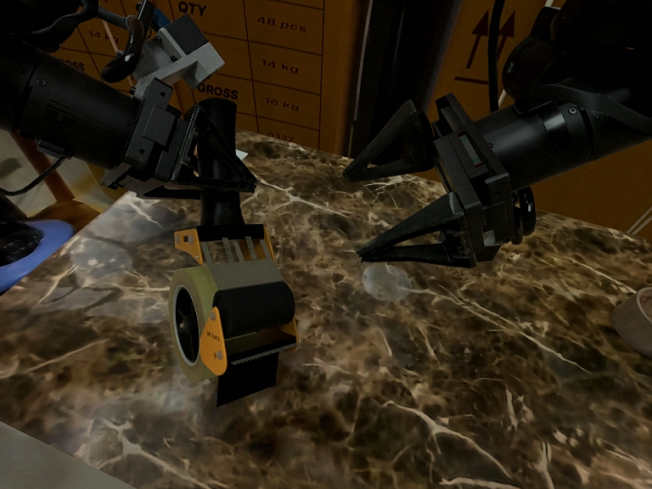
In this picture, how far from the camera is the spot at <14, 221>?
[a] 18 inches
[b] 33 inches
b
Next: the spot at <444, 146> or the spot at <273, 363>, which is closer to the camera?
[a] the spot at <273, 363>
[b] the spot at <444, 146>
b
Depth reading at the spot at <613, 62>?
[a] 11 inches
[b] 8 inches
b
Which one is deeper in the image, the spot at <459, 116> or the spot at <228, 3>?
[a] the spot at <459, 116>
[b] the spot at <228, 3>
b
